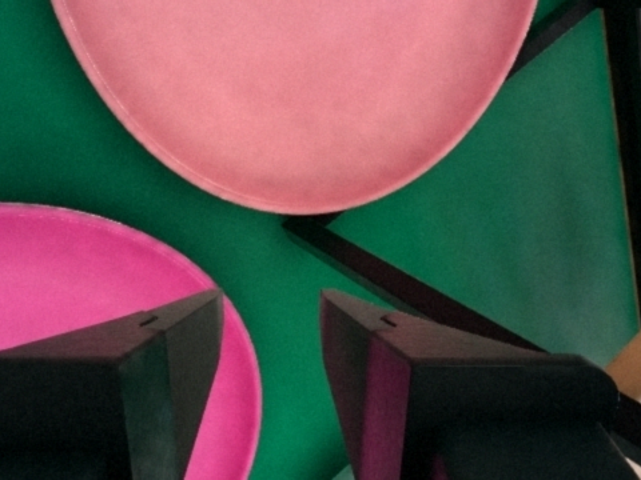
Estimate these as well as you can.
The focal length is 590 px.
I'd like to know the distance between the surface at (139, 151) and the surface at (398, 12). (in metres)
about 0.121 meters
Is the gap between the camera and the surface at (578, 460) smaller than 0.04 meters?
no
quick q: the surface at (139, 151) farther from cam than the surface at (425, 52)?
no
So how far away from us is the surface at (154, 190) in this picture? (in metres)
about 0.217 meters
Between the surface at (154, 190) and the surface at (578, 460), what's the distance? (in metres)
about 0.176 meters
